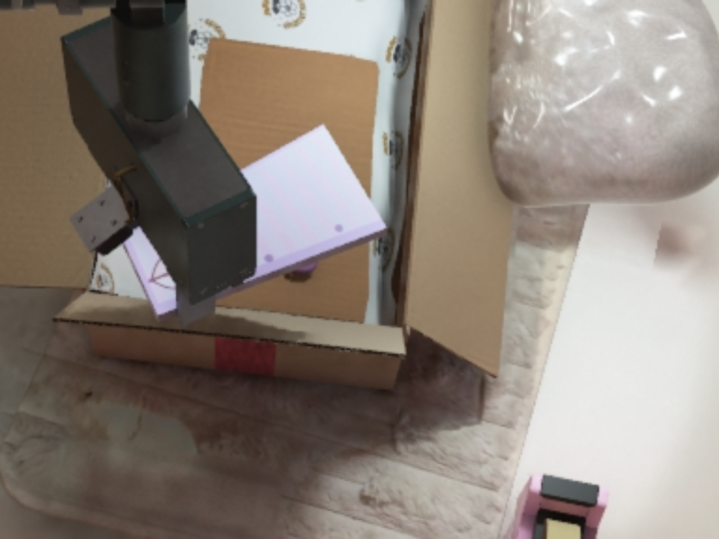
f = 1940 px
(1) Distance of the spot at pixel (538, 465) from the lens (meters)? Just the number.
Solution: 1.49
(2) How far off is the spot at pixel (557, 418) from whoever took this picture (meters)? Just the number.
Solution: 1.51
(3) Calculate the distance from the spot at pixel (336, 64) to the spot at pixel (446, 130). Answer in meters. Just the number.
Solution: 0.11
